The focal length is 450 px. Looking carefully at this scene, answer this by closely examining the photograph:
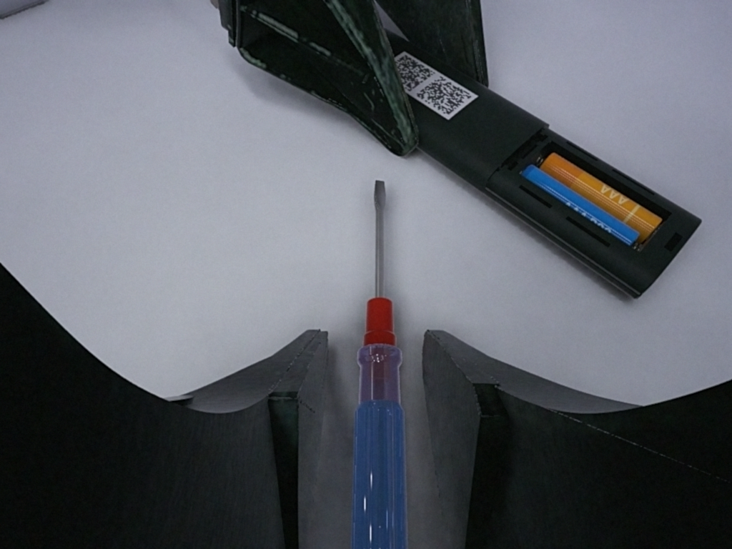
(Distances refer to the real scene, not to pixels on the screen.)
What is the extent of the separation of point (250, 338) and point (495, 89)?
15.1cm

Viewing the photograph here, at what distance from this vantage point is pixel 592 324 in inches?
5.71

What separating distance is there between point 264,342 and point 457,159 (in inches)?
3.72

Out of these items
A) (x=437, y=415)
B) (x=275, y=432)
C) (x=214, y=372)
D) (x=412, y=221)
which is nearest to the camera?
(x=275, y=432)

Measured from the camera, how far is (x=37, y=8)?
232mm

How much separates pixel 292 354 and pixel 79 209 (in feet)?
0.417

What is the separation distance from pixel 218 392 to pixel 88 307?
11.0 centimetres

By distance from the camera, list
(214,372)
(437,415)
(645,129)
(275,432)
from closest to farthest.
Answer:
(275,432)
(437,415)
(214,372)
(645,129)

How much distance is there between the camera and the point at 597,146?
18.2 centimetres

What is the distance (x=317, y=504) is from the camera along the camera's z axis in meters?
0.121

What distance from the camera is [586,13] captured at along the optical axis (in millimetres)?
225

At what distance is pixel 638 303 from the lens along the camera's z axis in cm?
14.8

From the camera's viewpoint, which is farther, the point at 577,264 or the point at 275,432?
the point at 577,264

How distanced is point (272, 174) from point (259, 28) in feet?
0.180

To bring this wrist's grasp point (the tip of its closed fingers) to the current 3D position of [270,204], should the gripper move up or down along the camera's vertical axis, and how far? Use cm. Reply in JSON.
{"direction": "up", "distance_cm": 4.1}

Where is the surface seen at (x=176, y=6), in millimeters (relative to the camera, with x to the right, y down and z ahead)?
(-98, -139, 231)

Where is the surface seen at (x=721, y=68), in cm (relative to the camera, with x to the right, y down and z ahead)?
(16.3, -9.5, 20.5)

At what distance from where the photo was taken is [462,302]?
149mm

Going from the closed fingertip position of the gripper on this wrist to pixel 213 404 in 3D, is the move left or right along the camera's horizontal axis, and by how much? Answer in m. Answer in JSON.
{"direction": "left", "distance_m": 0.023}

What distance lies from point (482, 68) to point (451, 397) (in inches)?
5.71

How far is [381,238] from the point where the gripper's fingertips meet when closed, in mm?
38

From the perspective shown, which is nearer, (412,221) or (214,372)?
(214,372)

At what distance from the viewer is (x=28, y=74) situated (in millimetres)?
207

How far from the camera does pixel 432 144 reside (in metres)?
0.168

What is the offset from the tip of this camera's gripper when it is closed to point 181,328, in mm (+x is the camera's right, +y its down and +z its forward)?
(-63, 3, 21)

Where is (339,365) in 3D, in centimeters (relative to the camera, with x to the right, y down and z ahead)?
(-0.8, 2.8, 13.9)

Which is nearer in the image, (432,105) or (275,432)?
(275,432)
